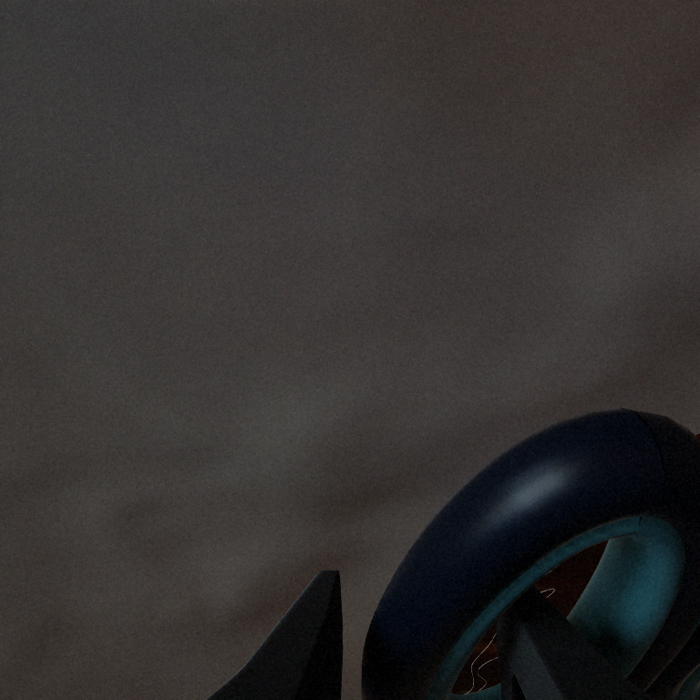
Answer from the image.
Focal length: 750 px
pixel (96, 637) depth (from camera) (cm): 49.1
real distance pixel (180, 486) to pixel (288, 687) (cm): 34.4
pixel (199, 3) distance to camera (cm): 25.4
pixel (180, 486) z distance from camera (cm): 40.7
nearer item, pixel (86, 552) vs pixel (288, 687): pixel (288, 687)
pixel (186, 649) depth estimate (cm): 50.9
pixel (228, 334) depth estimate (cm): 34.7
